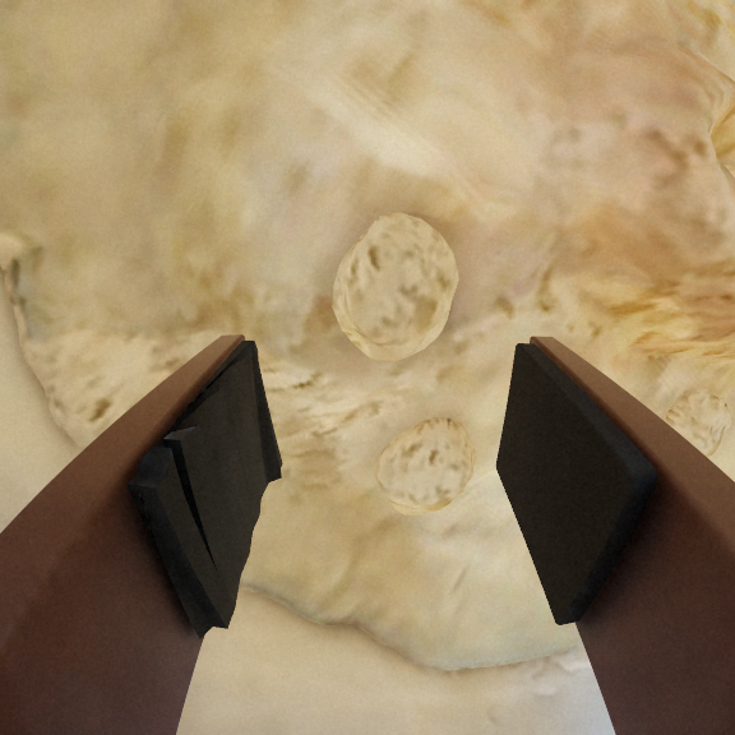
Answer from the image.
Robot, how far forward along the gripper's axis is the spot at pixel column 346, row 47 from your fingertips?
4.0cm in the pointing direction.
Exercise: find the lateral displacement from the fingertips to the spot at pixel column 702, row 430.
That's 12.4cm right.
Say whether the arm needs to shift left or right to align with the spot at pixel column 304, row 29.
My answer: left.
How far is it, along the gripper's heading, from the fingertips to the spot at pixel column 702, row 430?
About 3.6cm along the axis.
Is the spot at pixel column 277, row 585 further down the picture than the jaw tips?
Yes.
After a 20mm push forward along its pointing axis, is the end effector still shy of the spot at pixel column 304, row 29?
Yes
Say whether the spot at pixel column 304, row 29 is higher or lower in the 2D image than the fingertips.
The spot at pixel column 304, row 29 is higher in the 2D image.
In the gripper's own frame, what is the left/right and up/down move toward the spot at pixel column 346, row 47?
You'd move 0.9cm left and 7.6cm up.
